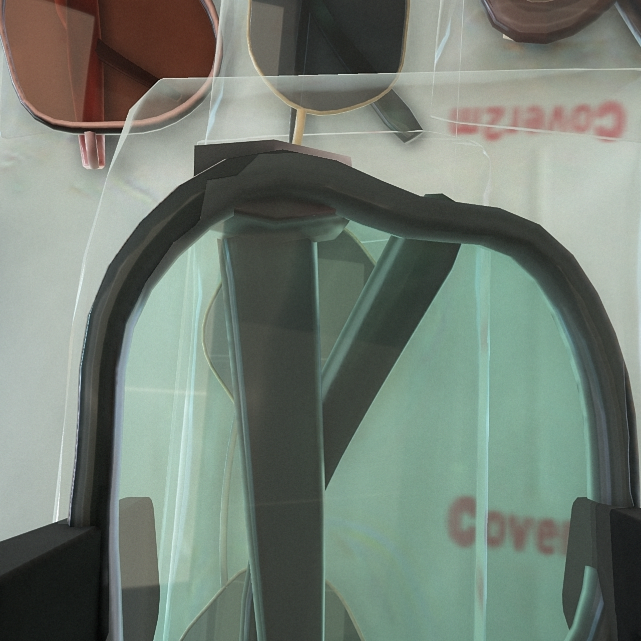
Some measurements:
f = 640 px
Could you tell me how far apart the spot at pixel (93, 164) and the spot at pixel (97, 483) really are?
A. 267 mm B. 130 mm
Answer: B. 130 mm
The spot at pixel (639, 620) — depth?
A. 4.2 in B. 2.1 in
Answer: B. 2.1 in
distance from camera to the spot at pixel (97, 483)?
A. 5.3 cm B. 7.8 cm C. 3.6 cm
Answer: A. 5.3 cm
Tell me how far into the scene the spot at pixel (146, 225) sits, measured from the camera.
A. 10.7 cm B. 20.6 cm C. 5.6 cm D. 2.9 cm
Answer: C. 5.6 cm
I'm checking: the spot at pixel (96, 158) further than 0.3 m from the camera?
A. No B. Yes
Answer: A. No
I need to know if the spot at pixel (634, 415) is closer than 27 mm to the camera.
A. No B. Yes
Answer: A. No
